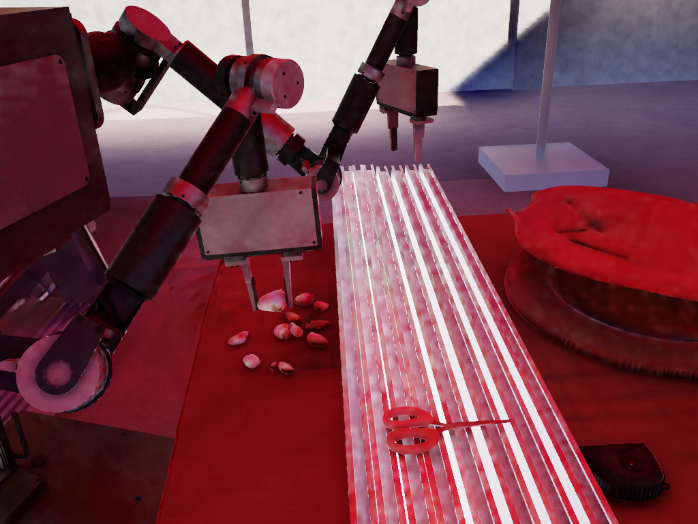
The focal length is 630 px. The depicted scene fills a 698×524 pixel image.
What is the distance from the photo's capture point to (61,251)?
7.608ft

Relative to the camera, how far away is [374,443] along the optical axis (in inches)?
25.75

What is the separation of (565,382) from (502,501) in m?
0.264

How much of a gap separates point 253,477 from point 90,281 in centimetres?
189.4

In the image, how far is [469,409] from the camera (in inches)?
28.92

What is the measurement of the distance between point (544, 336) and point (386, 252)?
1.035 feet

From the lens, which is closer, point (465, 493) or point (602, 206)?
point (465, 493)

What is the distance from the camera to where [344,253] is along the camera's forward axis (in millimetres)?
1106

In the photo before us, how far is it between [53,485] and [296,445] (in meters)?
0.688

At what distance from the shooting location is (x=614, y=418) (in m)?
0.752

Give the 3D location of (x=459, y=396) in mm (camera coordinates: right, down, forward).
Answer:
(127, 154, 728)

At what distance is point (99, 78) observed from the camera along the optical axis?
953 millimetres

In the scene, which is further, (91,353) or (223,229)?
(223,229)

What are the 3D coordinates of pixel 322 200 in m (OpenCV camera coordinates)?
(-0.046, -0.107, 1.099)

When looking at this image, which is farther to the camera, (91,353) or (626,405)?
(626,405)

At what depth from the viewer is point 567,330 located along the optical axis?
0.896 m

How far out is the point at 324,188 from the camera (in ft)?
3.578
